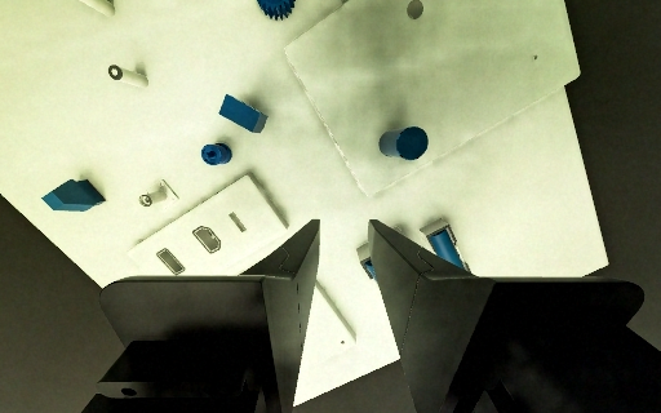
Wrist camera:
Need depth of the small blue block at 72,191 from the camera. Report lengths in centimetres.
about 14.6 centimetres

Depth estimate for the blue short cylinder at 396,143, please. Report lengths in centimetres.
about 10.8 centimetres

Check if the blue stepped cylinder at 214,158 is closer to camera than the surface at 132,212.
yep

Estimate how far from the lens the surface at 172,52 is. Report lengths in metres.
about 0.138 metres

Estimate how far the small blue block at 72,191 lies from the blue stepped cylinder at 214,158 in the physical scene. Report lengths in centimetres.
about 9.9 centimetres

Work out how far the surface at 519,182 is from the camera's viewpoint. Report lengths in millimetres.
about 167 millimetres

